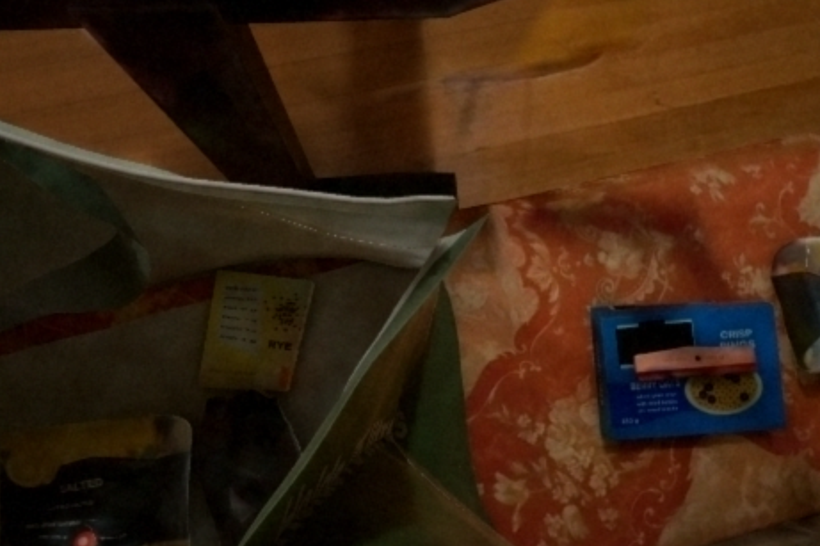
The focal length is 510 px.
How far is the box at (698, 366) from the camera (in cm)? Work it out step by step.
Actual size: about 20.0 cm
Edge pixels: (595, 374), (778, 361)
Size in pixels = sqrt((778 - 595)^2 + (374 - 361)^2) = 183 px
Depth = focal length * actual size / size in pixels = 510 * 20.0 / 183 = 55.7 cm
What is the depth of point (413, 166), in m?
1.007
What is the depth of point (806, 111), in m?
1.088
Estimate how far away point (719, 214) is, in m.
0.597
